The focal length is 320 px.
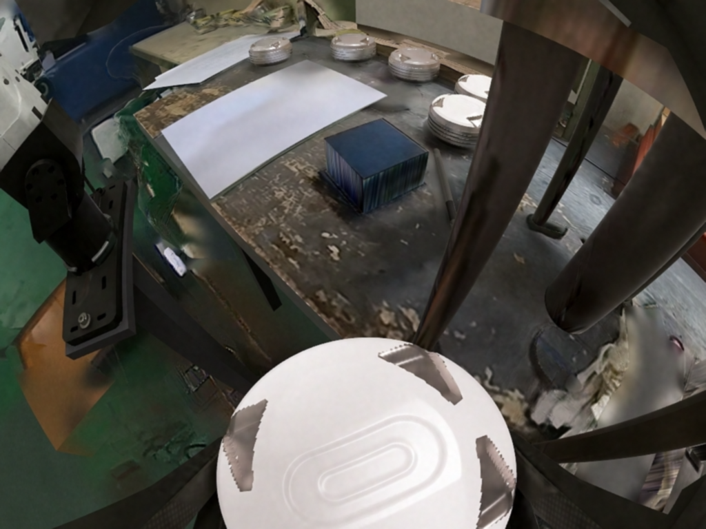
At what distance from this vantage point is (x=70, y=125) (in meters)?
0.178

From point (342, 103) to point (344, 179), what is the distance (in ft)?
0.579

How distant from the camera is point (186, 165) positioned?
0.339m

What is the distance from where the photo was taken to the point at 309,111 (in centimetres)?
39.0

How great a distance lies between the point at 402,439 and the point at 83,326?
274 mm

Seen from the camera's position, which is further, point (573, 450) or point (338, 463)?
point (573, 450)

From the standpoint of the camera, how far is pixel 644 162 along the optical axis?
0.309ft

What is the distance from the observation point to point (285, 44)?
0.483m

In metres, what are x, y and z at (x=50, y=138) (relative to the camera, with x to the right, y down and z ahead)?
(-0.213, -0.089, 0.143)

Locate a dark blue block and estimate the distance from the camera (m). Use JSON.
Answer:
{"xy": [358, 155], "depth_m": 0.275}

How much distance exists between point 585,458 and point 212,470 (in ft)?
0.543

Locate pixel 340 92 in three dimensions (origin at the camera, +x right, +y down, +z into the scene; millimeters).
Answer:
(-17, -248, 421)

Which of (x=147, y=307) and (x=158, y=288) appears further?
(x=158, y=288)

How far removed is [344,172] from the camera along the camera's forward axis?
0.934ft

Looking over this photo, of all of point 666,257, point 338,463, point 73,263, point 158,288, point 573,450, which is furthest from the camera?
point 158,288

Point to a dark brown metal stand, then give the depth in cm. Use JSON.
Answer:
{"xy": [541, 63], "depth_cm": 5.1}

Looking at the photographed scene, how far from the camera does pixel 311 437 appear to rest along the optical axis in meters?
0.065

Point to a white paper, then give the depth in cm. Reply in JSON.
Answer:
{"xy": [207, 66], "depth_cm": 54.3}

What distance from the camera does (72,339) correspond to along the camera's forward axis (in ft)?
0.648
